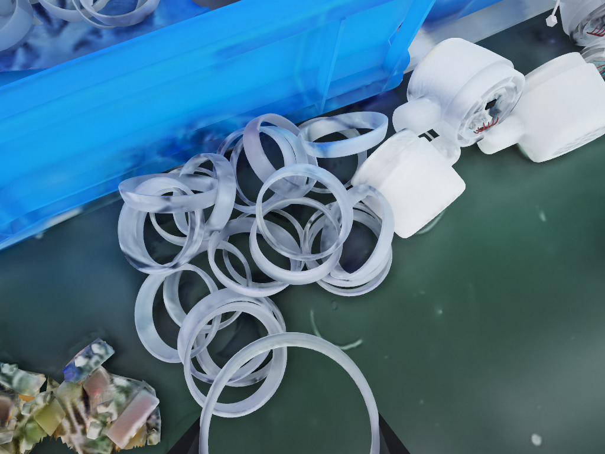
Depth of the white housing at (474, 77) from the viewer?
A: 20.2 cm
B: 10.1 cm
A

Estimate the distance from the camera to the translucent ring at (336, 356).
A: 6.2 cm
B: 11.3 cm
B

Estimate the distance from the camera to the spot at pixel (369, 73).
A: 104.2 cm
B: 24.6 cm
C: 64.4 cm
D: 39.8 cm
B

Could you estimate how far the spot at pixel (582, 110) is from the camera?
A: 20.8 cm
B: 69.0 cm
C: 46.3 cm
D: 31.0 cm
A

